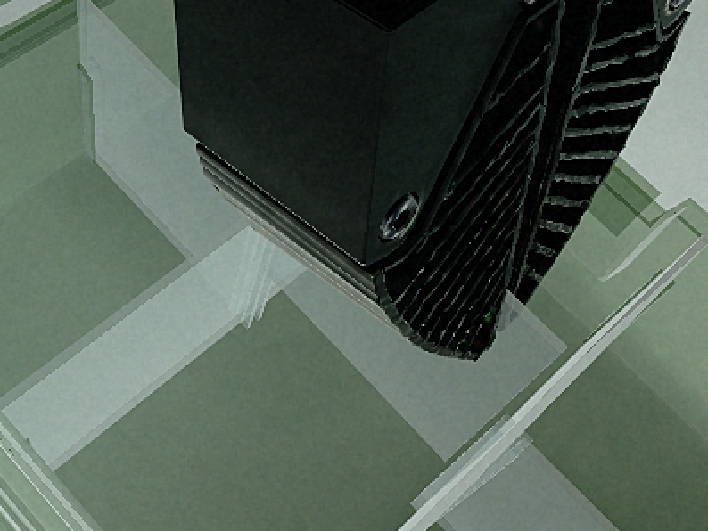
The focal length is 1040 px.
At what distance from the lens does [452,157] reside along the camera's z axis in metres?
0.100

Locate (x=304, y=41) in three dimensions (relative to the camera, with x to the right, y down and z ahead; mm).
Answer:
(-4, -19, 87)

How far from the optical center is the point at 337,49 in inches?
3.31

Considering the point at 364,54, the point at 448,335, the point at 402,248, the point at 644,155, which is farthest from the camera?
the point at 644,155

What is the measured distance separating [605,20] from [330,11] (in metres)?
0.044

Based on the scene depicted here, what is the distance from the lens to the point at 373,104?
8.5 centimetres

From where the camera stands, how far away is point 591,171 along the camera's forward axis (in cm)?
13.9

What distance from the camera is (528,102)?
0.345ft

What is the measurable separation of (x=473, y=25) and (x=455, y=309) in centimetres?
4.5

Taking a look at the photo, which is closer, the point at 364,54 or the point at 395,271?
the point at 364,54

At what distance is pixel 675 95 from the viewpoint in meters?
0.264

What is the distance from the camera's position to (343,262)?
0.104 metres

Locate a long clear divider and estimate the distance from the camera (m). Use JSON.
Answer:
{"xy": [134, 360], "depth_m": 0.174}

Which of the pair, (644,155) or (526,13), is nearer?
(526,13)

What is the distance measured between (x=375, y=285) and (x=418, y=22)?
0.030m

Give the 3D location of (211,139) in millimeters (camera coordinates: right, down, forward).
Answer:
(-15, -13, 107)

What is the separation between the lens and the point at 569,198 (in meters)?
0.136
